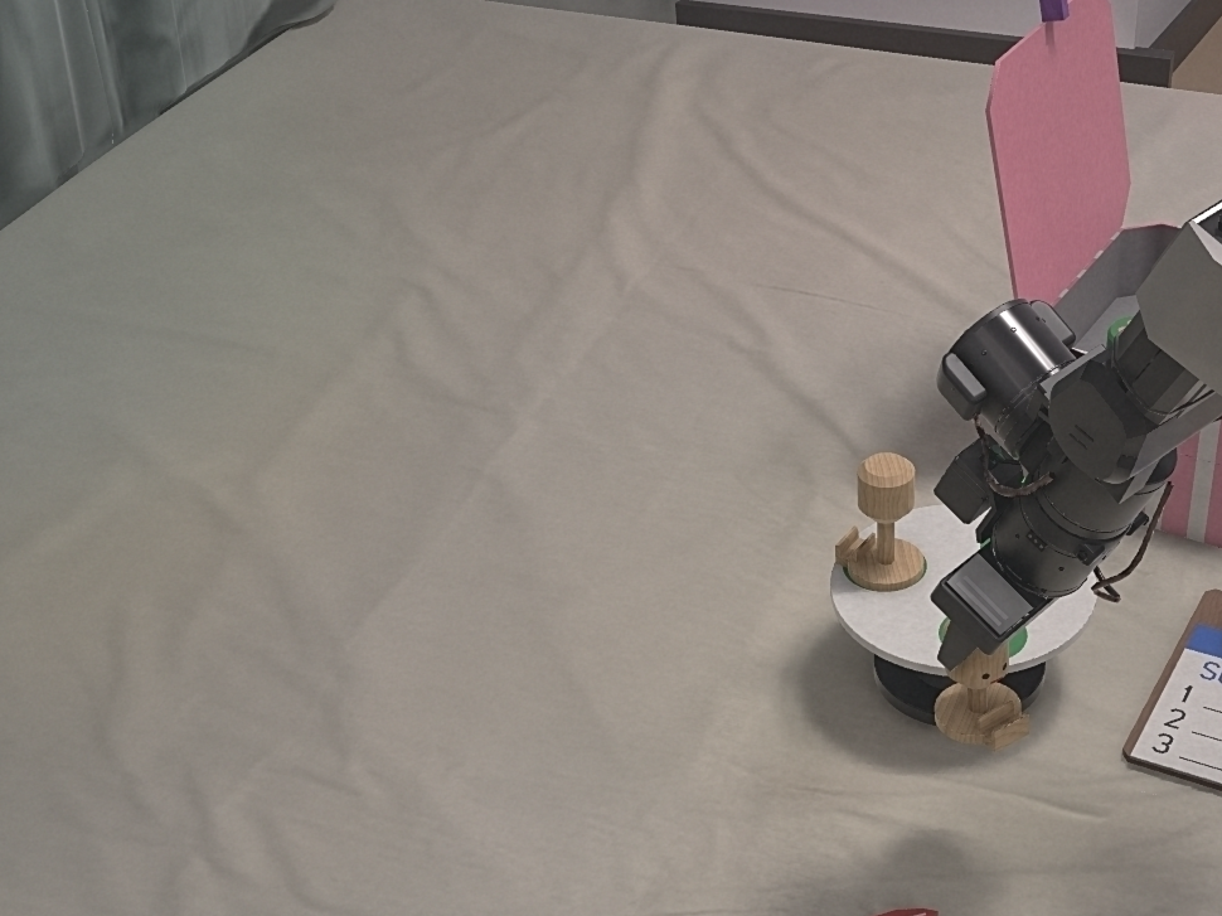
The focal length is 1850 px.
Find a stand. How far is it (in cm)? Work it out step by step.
Position in the image: (878, 479)
Endpoints: (879, 453), (879, 590)
Size in pixels = 590 - 453 = 137 px
True size ≈ 9.4 cm
Distance = focal length × true size / size in pixels = 1850 × 9.4 / 137 = 126.9 cm
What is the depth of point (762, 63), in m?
2.160
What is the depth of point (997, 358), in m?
0.941
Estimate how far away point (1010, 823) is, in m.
1.191
